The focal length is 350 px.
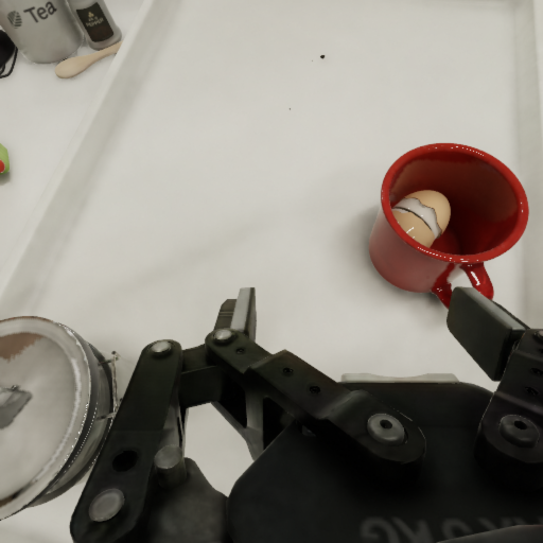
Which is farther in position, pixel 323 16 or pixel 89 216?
pixel 323 16

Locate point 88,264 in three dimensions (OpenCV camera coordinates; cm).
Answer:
(-16.9, -0.6, 31.9)

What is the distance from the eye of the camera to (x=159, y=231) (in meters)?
0.327

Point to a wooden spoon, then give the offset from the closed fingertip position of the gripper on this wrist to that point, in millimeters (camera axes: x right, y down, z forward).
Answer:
[67,72], offset (-284, -252, 252)

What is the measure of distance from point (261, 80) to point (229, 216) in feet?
0.586

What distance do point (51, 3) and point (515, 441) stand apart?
1.802 feet

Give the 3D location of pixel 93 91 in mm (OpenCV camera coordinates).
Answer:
(-211, -213, 411)

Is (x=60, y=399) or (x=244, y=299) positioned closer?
(x=244, y=299)

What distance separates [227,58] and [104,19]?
0.155 metres

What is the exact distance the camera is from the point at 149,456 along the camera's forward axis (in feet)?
0.227

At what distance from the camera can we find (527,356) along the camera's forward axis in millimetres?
91

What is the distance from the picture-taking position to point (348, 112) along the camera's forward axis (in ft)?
1.196

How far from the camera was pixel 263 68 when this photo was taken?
39.8 cm

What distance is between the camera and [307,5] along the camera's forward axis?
433 millimetres

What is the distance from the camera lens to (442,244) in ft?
0.981

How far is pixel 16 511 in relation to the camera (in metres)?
0.162

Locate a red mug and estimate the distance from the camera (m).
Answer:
(495, 200), 0.245 m

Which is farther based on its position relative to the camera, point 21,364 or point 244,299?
point 21,364

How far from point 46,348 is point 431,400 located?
0.195 meters

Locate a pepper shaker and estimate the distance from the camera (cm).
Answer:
(103, 30), 41.8 cm
